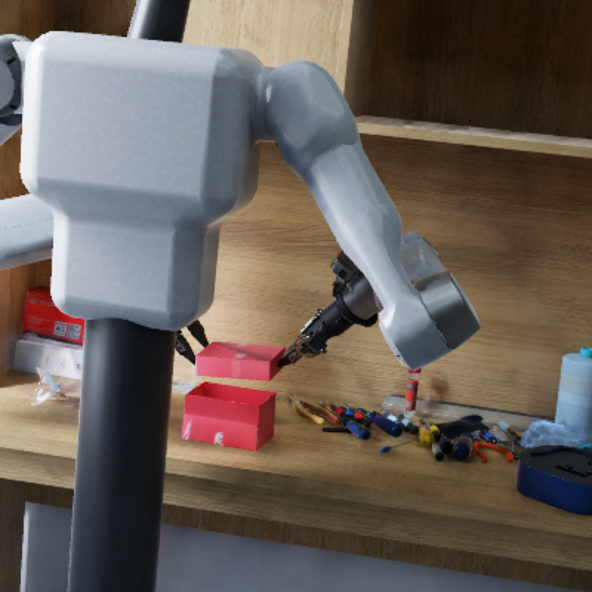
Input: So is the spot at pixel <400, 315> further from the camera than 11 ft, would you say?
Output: Nope.
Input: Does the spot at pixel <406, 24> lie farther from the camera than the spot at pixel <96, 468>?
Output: Yep.
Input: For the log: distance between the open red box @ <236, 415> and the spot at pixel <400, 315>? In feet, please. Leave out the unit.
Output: 1.7
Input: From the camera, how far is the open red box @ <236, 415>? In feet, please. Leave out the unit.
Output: 6.8
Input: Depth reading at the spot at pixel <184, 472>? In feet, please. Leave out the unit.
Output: 6.6
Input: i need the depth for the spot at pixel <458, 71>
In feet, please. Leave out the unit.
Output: 7.6
